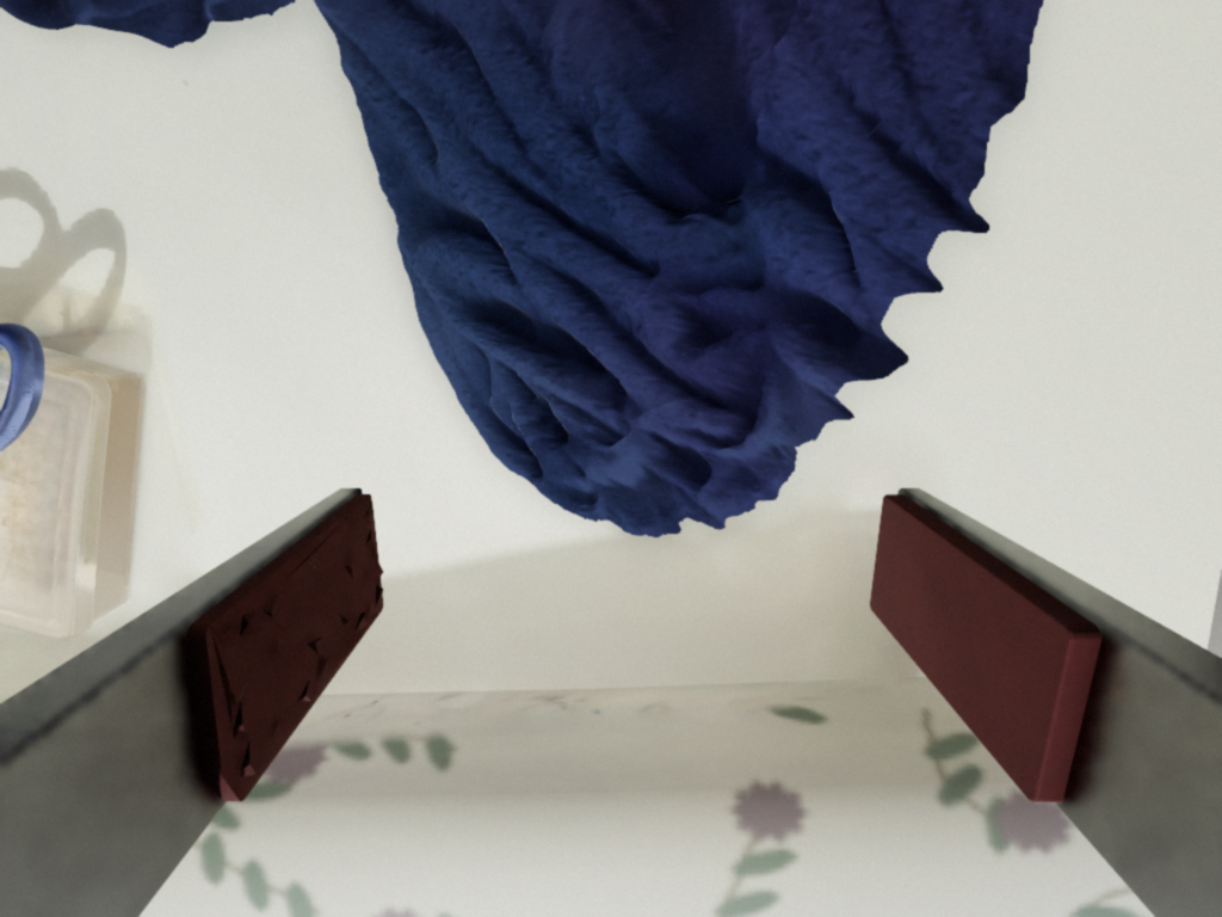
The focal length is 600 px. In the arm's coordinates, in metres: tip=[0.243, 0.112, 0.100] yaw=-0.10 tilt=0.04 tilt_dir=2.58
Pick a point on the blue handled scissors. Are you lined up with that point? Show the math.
Blue handled scissors: at (28, 345)
Going straight down, the gripper lands at: (631, 413)
Gap right in the picture ≈ -0.226 m
Gap up in the picture ≈ 0.027 m
Picture right, in the arm's axes = (cos(yaw), sin(yaw)) = (cos(-0.10), sin(-0.10)) = (0.995, -0.100)
Picture up, in the arm's axes = (-sin(yaw), cos(yaw)) = (0.100, 0.995)
Move = gap right · picture right + gap up · picture up = -0.226 · (0.995, -0.100) + 0.027 · (0.100, 0.995) = (-0.222, 0.049) m
New position = tip + move = (0.243, 0.112) + (-0.222, 0.049) = (0.021, 0.161) m
Distance to move = √((-0.222)² + 0.049²) = 0.227 m
Lined up (within 0.02 m)? 0.227 ≥ 0.02, so no
